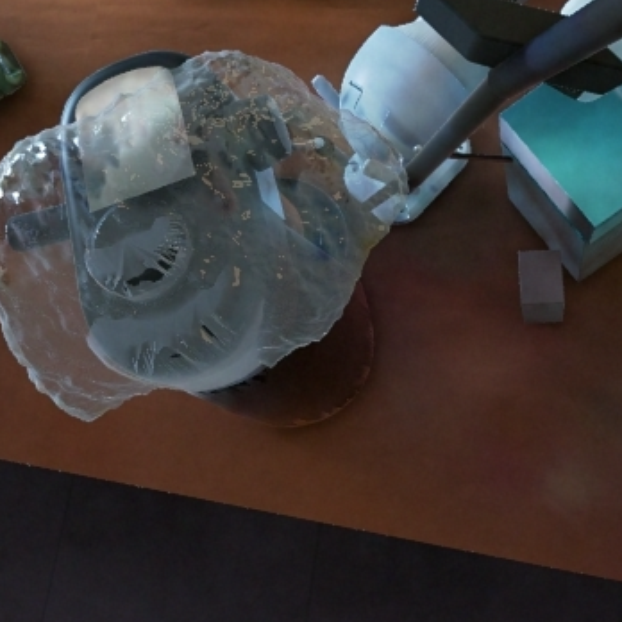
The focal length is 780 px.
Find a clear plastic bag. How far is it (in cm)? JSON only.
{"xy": [111, 179], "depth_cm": 44.1}
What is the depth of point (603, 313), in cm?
66.0
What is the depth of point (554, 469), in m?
0.635
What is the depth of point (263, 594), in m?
1.635
